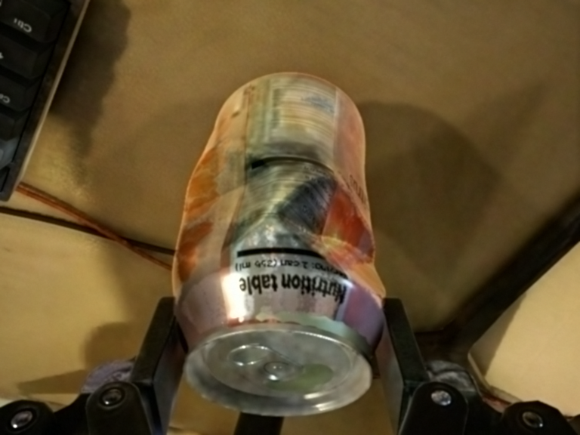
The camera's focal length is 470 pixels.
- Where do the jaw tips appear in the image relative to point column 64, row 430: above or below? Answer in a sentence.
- In the image, the jaw tips are above point column 64, row 430.
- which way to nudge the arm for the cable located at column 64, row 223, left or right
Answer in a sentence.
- Relative to the end effector, the cable located at column 64, row 223 falls on the left.
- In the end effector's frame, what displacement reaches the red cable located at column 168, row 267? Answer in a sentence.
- You'd move 8.4 centimetres to the left, 8.4 centimetres down and 15.8 centimetres forward.
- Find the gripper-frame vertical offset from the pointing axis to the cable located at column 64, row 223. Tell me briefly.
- It's 4.4 centimetres down.
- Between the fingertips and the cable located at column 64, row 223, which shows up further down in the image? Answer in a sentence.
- The fingertips are further down in the image.
